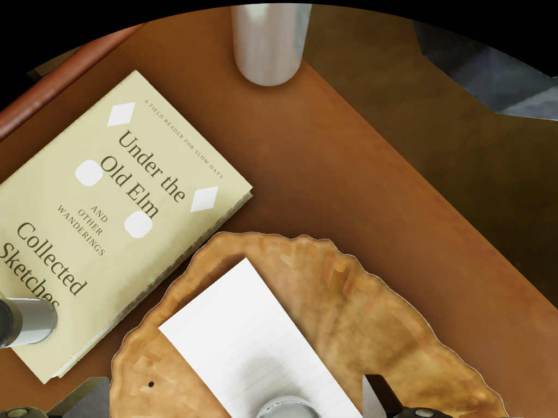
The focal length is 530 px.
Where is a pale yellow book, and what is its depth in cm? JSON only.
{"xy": [111, 194], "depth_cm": 39.8}
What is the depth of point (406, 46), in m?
0.96
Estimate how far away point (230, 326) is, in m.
0.39
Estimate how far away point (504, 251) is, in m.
0.90
